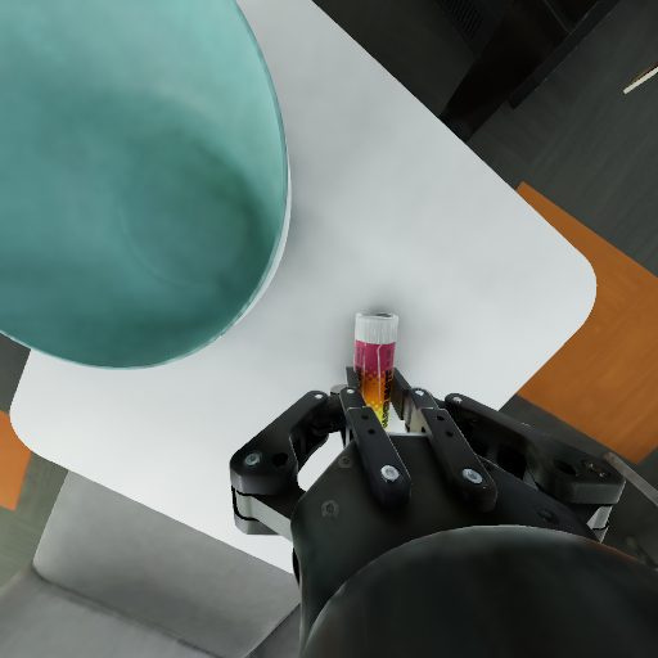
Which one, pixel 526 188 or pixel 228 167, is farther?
pixel 526 188

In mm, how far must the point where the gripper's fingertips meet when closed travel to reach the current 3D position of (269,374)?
84

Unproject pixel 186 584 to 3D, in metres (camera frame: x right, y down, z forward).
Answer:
(-0.345, 0.619, 0.497)

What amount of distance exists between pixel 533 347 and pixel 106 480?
1.339 ft

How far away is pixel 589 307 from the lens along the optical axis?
0.156 m

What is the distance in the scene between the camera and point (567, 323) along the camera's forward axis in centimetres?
15.9

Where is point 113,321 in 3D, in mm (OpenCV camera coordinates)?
(-137, -4, 130)

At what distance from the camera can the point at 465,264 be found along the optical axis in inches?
5.94

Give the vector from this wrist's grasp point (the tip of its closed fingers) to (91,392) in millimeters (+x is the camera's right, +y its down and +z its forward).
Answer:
(-242, 16, 15)

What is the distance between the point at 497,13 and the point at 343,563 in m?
1.065

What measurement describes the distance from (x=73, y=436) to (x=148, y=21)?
303mm

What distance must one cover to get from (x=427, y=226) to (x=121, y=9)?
0.187m

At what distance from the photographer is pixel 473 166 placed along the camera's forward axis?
0.137 meters

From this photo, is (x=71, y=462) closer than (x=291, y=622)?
Yes

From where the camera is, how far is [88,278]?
0.135 m

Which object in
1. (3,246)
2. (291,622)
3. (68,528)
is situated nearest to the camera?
(3,246)

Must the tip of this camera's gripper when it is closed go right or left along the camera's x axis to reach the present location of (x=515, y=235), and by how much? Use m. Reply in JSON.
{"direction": "right", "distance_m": 0.100}

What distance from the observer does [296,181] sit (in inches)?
5.56

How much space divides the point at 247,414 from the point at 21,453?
167.0cm

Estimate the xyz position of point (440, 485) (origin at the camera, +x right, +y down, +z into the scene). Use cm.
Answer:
(3.6, 5.1, 6.6)

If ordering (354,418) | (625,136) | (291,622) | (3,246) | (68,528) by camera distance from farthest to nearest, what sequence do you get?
1. (625,136)
2. (291,622)
3. (68,528)
4. (3,246)
5. (354,418)

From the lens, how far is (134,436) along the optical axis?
190 mm

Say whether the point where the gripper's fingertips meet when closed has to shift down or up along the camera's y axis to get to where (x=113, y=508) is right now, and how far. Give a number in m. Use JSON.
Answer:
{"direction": "down", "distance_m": 0.353}

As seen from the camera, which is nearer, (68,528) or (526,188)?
(68,528)

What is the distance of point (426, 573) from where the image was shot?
0.030m

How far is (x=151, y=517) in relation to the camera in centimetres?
45.3

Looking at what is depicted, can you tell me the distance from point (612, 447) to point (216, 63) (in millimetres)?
1662
